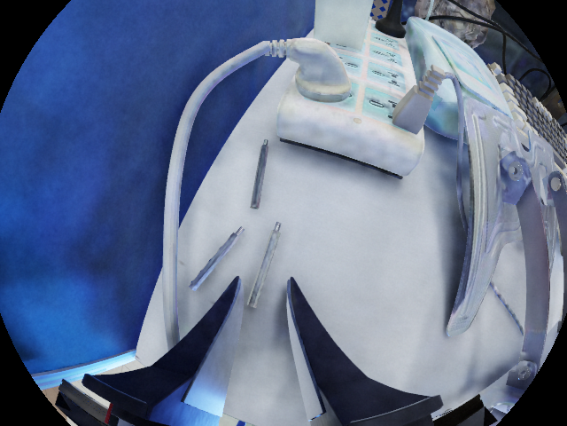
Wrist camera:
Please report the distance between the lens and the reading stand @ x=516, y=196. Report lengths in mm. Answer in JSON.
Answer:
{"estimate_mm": 71}
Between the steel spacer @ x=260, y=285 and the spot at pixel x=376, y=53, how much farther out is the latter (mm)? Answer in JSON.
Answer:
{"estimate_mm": 27}
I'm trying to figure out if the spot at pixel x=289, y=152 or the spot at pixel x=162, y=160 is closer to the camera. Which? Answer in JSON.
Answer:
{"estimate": "spot at pixel x=162, y=160"}
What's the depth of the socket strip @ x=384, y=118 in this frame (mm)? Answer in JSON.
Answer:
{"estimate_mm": 105}
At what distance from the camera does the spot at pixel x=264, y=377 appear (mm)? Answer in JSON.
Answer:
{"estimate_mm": 93}
